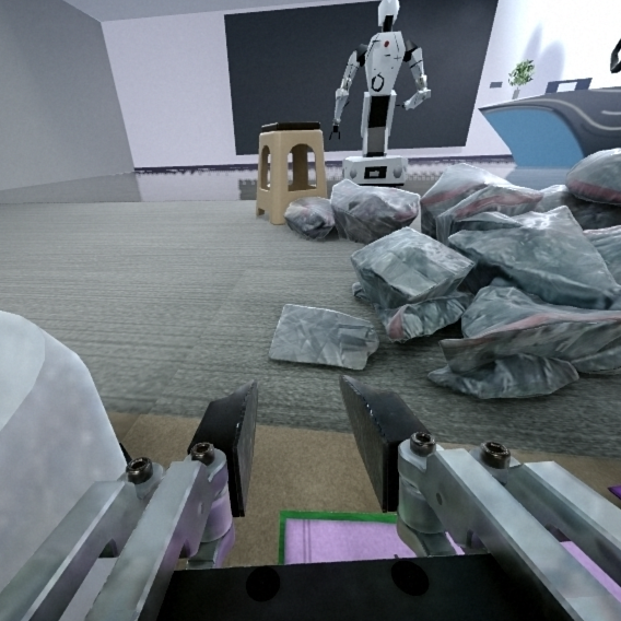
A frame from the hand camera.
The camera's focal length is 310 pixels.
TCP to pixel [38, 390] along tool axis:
3.3 cm
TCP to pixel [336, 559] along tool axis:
5.6 cm
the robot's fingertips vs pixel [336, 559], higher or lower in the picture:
higher
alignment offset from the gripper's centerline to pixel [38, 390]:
14.3 cm left, 2.0 cm down
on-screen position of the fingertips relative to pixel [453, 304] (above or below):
below
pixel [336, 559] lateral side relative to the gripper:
right
